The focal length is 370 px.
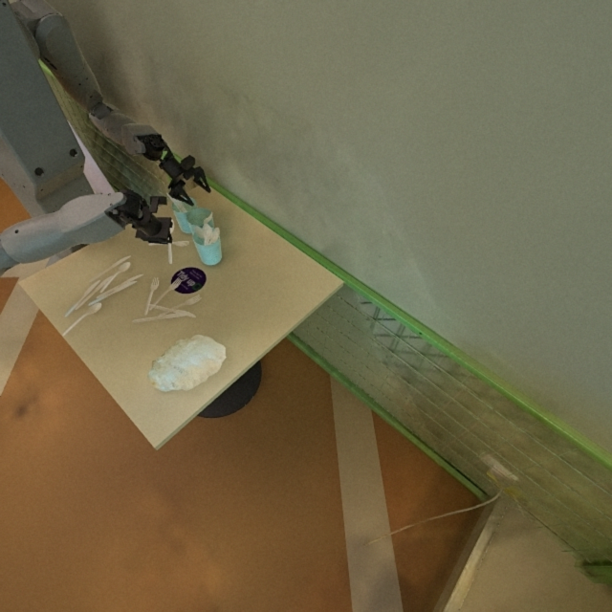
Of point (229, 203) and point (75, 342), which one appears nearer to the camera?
point (75, 342)

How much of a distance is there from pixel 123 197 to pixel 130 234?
0.532 m

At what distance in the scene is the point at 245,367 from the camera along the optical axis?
1108mm

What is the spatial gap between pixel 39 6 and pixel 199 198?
2.343 feet

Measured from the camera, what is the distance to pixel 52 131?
1064mm

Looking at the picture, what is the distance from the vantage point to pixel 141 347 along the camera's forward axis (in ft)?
3.709

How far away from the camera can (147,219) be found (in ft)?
3.311

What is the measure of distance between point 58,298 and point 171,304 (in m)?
0.374

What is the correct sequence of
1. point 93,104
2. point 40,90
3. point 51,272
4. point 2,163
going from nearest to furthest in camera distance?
point 40,90, point 2,163, point 51,272, point 93,104

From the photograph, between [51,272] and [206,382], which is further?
[51,272]

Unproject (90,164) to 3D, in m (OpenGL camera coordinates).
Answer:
(-1.163, 0.761, -1.972)

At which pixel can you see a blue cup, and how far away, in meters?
(213, 255), 1.296 meters

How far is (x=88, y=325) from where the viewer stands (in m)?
1.167

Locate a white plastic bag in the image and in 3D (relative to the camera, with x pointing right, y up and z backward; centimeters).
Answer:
[186,368], at (-33.8, -17.8, -103.8)

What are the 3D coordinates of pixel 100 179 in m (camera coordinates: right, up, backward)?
(-1.149, 0.710, -2.049)

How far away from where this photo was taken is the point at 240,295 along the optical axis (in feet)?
4.142

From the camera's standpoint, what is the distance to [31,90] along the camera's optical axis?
0.974 meters

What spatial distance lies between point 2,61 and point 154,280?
67.5 centimetres

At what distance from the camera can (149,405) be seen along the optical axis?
3.369 feet
